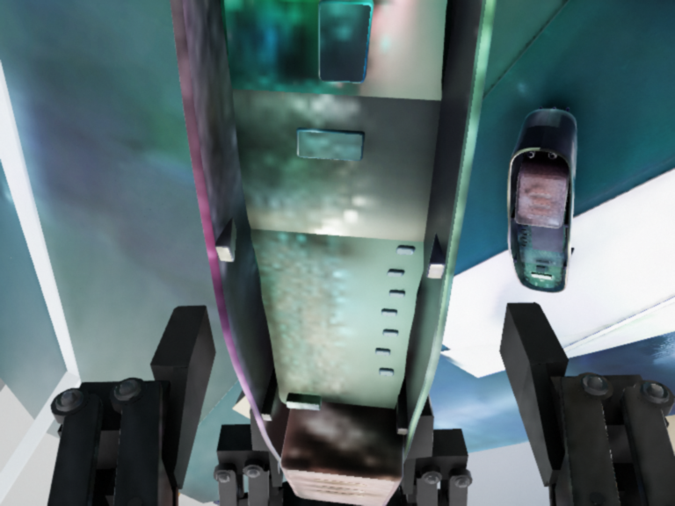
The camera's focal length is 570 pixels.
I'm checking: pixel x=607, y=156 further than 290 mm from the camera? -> yes
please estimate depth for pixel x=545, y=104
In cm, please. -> 36.8 cm
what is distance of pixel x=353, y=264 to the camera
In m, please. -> 0.113 m
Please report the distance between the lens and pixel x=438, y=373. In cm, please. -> 77.3 cm
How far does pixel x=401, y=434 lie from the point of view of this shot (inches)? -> 5.8 in
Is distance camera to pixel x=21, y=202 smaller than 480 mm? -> no
